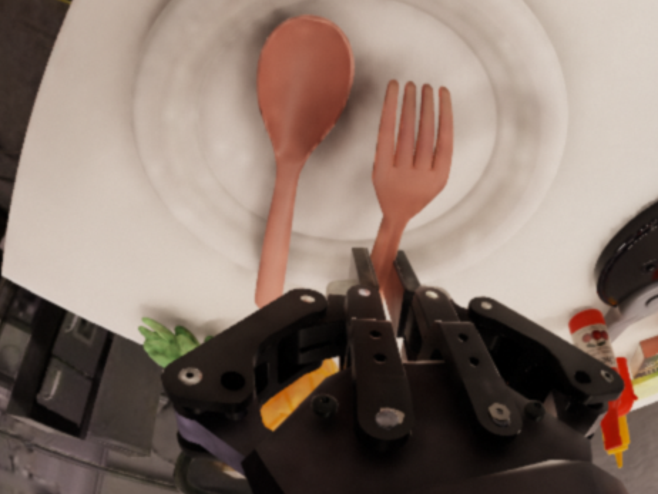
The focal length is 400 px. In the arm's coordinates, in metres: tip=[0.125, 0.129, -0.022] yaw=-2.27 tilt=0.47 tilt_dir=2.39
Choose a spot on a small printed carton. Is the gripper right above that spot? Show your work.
Small printed carton: pixel (648, 358)
Going straight down, the gripper lands at: (374, 211)
Offset right in the image ~ 0.321 m
Offset up in the image ~ -0.136 m
Image right, in the arm's axes = (cos(yaw), sin(yaw)) = (cos(-2.27), sin(-2.27)) = (-0.644, -0.765)
Image up, in the arm's axes = (-sin(yaw), cos(yaw)) = (0.765, -0.644)
Move = offset right * image right + offset up * image up = 0.321 * (-0.644, -0.765) + (-0.136) * (0.765, -0.644) = (-0.311, -0.158) m
New position = tip + move = (0.125, 0.129) + (-0.311, -0.158) = (-0.186, -0.029) m
Length of the move = sqrt((-0.311)**2 + (-0.158)**2) = 0.349 m
Lined up (within 0.02 m)? 0.349 >= 0.02, so no
